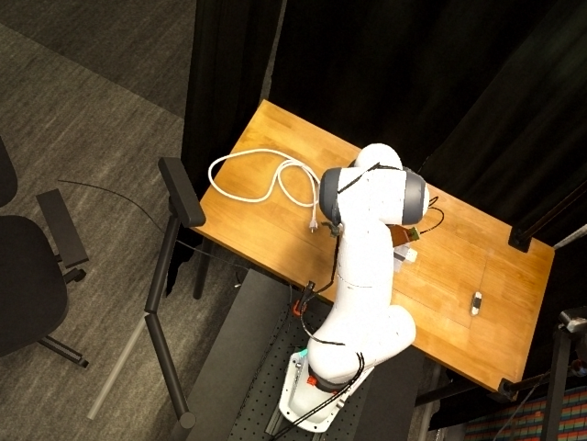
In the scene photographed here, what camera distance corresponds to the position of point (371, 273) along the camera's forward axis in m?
1.017

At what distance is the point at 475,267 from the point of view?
187.7 cm

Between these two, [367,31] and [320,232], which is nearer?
[367,31]

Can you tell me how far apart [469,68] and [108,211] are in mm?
1665

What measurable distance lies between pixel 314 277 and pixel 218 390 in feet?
1.552

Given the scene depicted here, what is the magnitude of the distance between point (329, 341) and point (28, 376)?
1.520 meters

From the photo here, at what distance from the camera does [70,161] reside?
253.1 cm

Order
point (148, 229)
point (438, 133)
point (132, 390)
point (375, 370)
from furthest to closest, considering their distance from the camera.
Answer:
point (148, 229) > point (132, 390) > point (438, 133) > point (375, 370)

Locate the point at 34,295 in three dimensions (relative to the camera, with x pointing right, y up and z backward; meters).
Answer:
(-0.848, -0.245, -1.768)

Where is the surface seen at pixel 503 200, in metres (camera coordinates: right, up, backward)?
(0.767, 0.072, -1.969)

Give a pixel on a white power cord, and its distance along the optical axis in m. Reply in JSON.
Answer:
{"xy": [293, 162], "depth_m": 1.891}

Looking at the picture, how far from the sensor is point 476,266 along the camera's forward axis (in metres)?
1.879

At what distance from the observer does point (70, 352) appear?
207.2cm

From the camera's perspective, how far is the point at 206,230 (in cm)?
171.2

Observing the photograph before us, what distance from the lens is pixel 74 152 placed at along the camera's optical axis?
8.383 ft

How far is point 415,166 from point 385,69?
43.2 cm

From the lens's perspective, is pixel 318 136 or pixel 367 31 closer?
pixel 367 31

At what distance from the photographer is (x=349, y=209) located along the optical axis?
1.041 metres
